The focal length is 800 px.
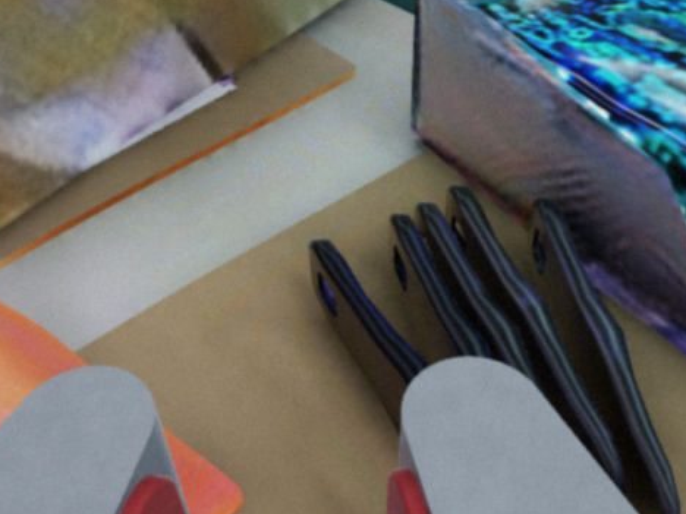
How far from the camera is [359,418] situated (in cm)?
20.5

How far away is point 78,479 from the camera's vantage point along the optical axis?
3.87 inches

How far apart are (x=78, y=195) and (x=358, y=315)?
123mm

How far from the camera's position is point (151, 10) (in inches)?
10.56

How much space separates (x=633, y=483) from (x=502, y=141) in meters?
0.108

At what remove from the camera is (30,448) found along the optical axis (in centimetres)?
10.2

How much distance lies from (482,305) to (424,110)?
9.6 centimetres

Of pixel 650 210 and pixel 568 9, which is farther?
pixel 568 9

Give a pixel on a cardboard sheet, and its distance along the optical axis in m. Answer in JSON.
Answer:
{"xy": [289, 73], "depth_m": 0.313}

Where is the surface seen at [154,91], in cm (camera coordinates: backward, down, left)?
(-28.5, -5.9, 6.7)

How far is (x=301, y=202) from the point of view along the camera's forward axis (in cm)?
26.6

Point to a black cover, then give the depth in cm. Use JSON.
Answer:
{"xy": [348, 314], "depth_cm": 20.2}

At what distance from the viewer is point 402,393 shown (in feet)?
0.604

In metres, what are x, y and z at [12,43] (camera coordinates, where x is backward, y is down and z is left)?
(-0.233, -0.062, 0.096)

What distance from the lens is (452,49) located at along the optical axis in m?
0.241

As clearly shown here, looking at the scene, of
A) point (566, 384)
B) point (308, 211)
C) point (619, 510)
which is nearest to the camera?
point (619, 510)

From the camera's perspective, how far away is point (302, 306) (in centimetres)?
23.1

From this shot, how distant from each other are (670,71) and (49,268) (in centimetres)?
18.8

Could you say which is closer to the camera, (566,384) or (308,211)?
(566,384)
